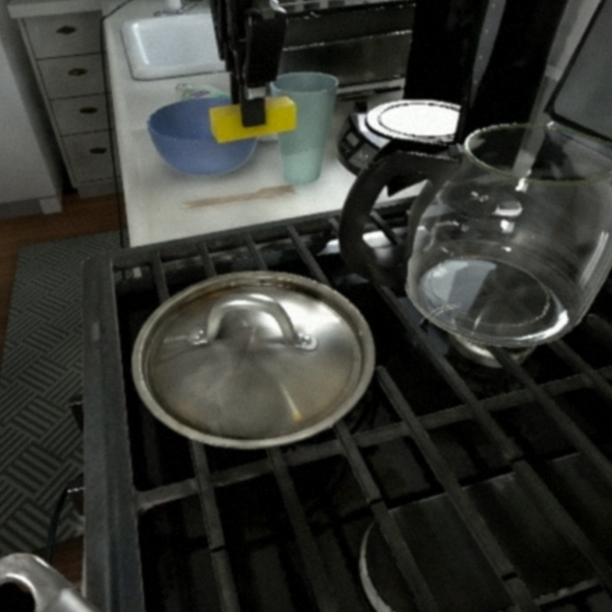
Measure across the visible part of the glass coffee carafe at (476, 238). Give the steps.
Actual size ≈ 16.5 cm
Opposite edges: (476, 133), (476, 342)
Apparent size = 342 − 133 = 209 px
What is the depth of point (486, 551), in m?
0.27
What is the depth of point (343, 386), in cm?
35.5
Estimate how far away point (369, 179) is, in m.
0.35
